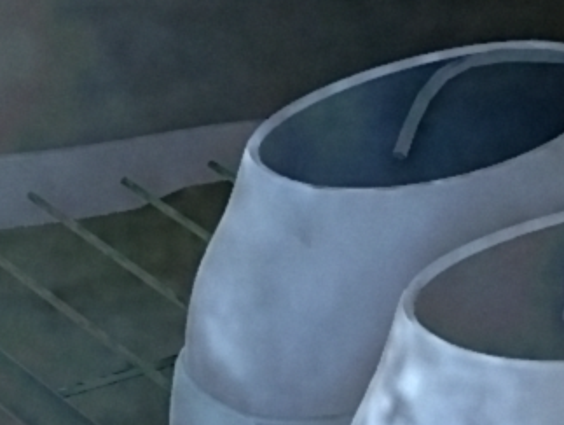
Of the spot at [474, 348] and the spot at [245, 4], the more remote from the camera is the spot at [245, 4].
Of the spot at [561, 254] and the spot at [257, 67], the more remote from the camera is the spot at [257, 67].
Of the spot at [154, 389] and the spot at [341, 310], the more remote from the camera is the spot at [154, 389].
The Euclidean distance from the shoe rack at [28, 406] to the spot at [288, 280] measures 2.9 in.
